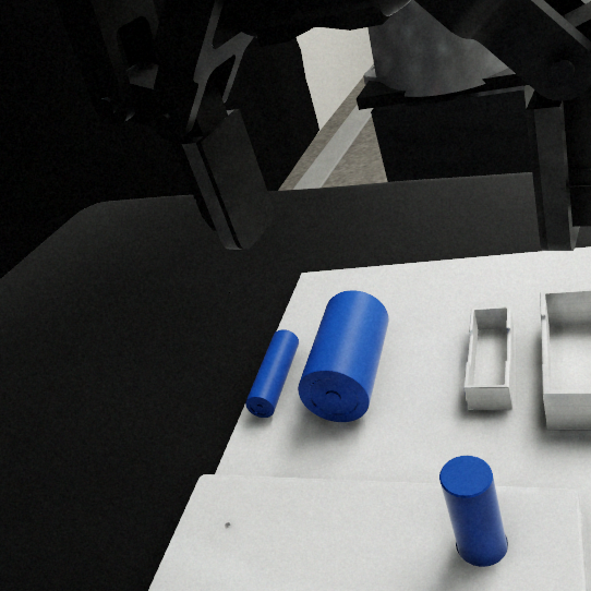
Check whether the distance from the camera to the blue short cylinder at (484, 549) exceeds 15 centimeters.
yes

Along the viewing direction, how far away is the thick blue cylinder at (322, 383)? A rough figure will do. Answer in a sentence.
The camera is separated from the thick blue cylinder at (322, 383) by 30 centimeters.

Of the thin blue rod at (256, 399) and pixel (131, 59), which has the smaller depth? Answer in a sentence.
Between the thin blue rod at (256, 399) and pixel (131, 59), the lens is nearest to pixel (131, 59).

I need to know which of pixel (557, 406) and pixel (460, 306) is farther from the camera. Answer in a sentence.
Measured from the camera, the farther of pixel (557, 406) and pixel (460, 306) is pixel (460, 306).

